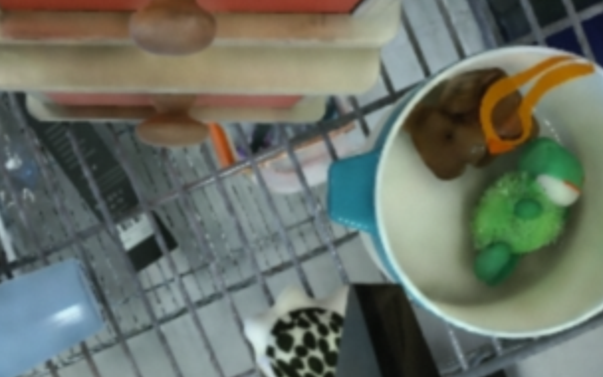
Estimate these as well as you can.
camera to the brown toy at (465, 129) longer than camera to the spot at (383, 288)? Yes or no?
Yes.
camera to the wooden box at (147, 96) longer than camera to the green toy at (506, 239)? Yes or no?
No.
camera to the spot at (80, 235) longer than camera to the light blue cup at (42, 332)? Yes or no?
Yes.
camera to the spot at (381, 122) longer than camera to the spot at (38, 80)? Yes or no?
Yes.
